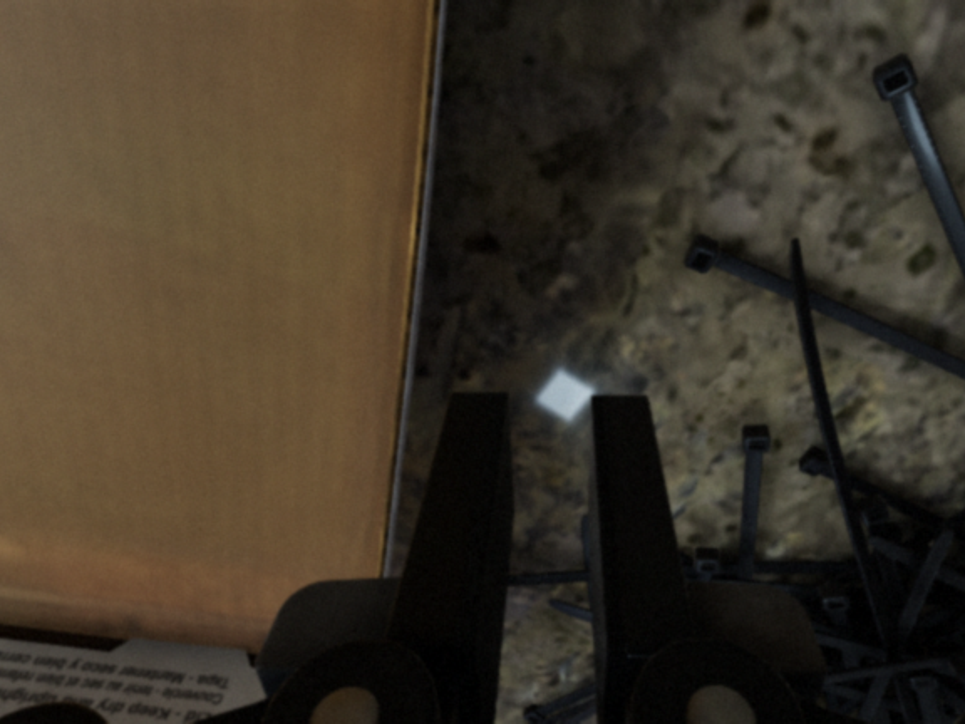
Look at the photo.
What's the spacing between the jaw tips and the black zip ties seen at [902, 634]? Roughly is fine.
16 cm
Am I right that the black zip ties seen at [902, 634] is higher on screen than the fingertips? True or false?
false
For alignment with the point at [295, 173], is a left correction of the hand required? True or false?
true
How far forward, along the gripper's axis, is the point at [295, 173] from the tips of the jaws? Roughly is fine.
8 cm
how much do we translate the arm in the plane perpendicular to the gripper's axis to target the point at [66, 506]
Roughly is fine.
left: 15 cm; down: 8 cm
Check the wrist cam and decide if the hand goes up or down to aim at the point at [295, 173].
up
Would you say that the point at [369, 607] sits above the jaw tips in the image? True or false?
false
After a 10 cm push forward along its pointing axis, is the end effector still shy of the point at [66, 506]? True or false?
false
